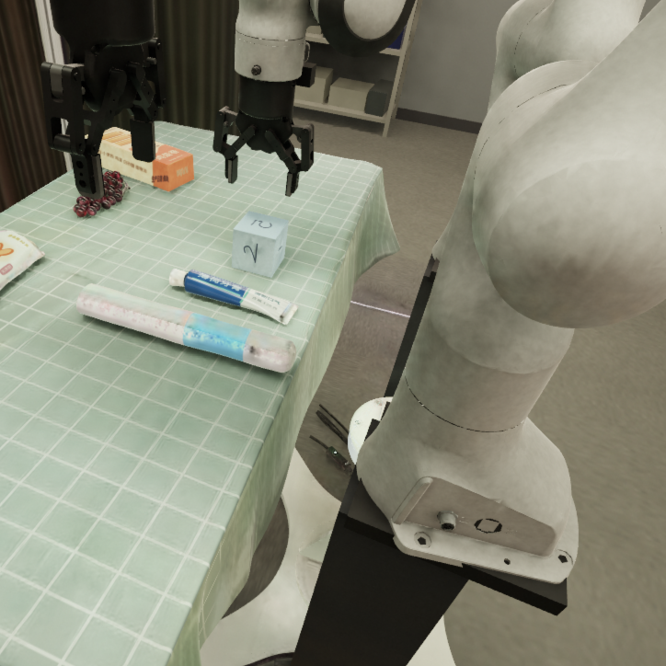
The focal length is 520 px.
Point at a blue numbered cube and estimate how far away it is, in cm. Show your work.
Location: (258, 229)
Opposite edges: (251, 272), (265, 214)
Span in pixels = √((265 - 251)² + (272 - 214)²) = 60 px
Real span ≈ 9.8 cm
Distance = focal length · real span / span in pixels = 520 · 9.8 / 60 = 84.9 cm
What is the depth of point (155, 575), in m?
0.464
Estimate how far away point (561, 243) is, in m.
0.243
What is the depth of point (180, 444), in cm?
57.5
